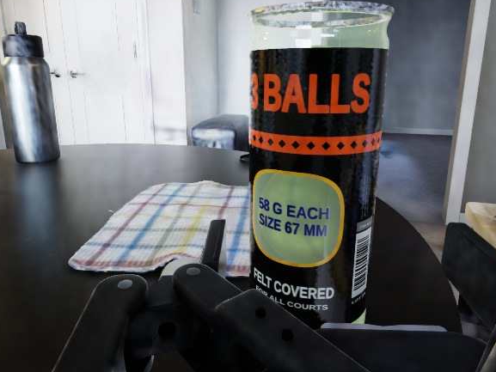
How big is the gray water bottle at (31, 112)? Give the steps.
True size ≈ 21.1 cm
Edges: (23, 56), (39, 163)
Size in pixels = √((39 - 23)² + (163 - 56)²) = 108 px
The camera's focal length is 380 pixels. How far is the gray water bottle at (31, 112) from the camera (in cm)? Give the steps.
Distance = focal length · true size / size in pixels = 380 · 21.1 / 108 = 74.2 cm
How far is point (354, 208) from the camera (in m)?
0.200
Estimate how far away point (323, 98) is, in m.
0.182
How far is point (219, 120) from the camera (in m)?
2.054
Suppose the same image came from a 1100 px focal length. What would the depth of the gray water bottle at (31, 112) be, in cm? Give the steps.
Distance = focal length · true size / size in pixels = 1100 · 21.1 / 108 = 214.9 cm
